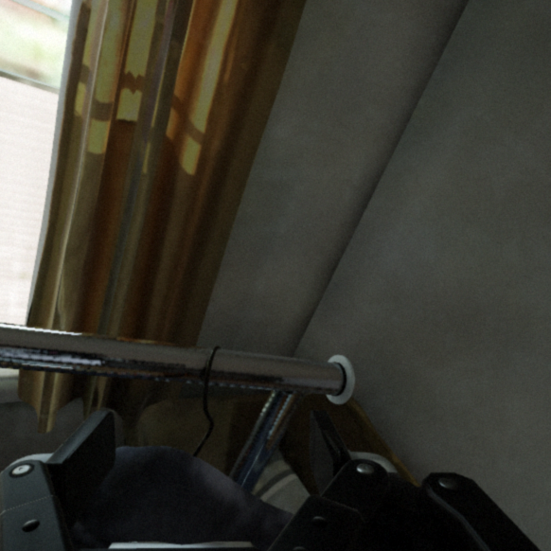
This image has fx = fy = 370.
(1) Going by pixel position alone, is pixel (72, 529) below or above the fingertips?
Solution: Below.
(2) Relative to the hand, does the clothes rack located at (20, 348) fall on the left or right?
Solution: Left.
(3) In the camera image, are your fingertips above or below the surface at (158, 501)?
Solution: Above.
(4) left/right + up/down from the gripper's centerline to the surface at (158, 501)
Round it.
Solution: 4 centimetres to the left, then 9 centimetres down.
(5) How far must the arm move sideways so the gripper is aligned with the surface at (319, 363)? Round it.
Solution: 7 centimetres to the right.
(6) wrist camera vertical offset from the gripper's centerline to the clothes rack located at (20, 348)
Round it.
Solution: 2 centimetres up.
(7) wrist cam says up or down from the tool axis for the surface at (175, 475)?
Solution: Down.
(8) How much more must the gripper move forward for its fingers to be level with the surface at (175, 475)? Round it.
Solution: 8 centimetres.
